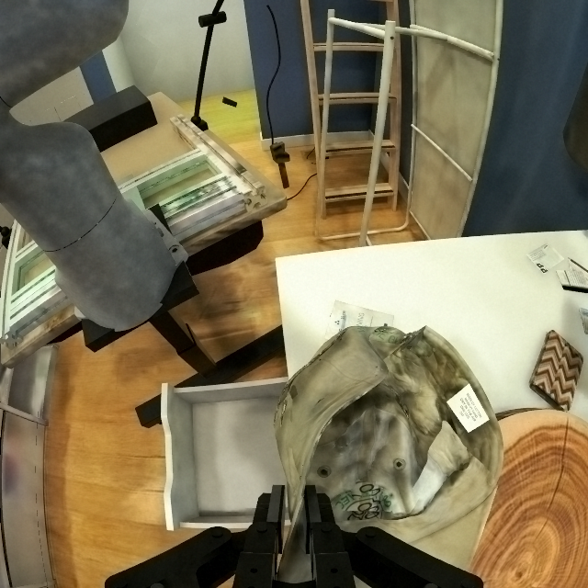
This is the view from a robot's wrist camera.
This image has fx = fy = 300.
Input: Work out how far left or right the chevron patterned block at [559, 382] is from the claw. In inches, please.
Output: Roughly 14.3 in to the right for the chevron patterned block at [559, 382].
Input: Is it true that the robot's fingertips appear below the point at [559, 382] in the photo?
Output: Yes.
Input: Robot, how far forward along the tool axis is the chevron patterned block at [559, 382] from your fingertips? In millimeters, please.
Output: Roughly 149 mm.
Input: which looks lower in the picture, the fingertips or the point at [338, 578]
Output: The point at [338, 578] is lower in the picture.
